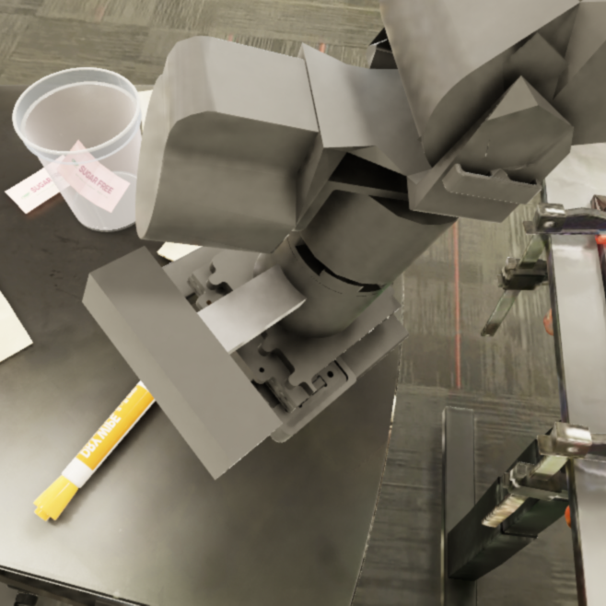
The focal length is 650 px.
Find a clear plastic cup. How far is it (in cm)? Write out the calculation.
Location: (47, 110)
Edge pixels: (77, 68), (77, 218)
Size in the image = 218 - 68 = 150 px
True size ≈ 12.3 cm
Distance from the camera = focal length * true size / size in the image = 650 * 12.3 / 150 = 53.3 cm
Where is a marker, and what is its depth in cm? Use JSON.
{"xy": [106, 442], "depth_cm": 45.0}
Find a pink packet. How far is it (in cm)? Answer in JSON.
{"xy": [28, 198], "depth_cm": 58.0}
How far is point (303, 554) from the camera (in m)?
0.432
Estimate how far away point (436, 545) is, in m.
1.363
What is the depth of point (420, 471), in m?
1.449
